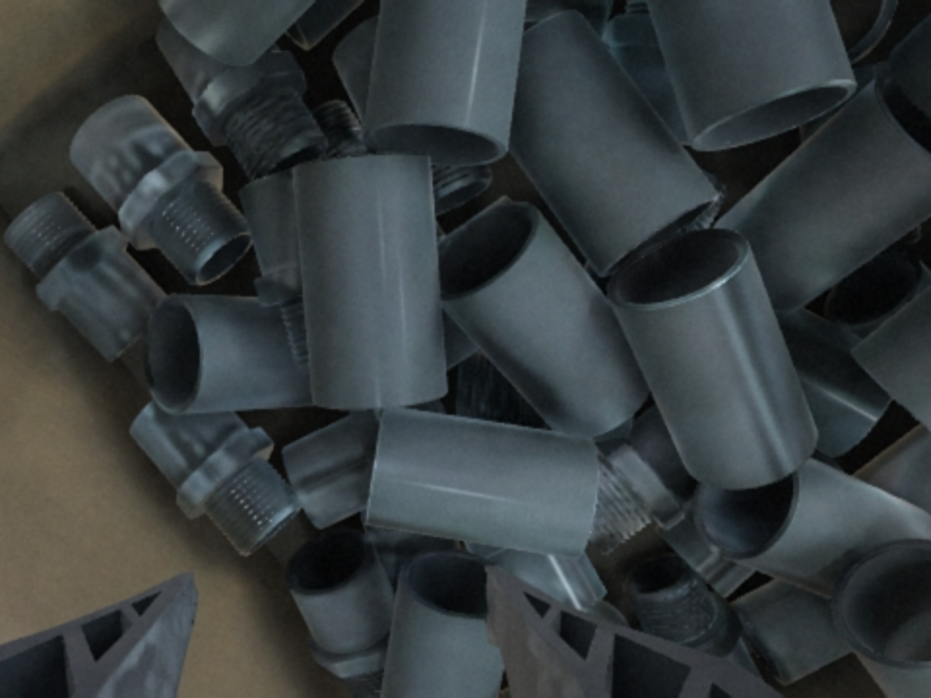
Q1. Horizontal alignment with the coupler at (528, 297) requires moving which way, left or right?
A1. Right

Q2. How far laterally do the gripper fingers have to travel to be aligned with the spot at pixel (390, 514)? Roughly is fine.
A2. Right: 1cm

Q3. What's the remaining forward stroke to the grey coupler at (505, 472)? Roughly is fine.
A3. 7cm

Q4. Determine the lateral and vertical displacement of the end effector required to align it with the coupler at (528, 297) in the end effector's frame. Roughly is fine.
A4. Right: 4cm, then up: 4cm

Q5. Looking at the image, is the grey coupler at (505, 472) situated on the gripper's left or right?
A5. Right

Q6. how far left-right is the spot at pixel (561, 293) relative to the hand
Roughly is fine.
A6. Right: 4cm

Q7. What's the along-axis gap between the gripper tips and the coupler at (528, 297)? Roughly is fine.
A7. 6cm

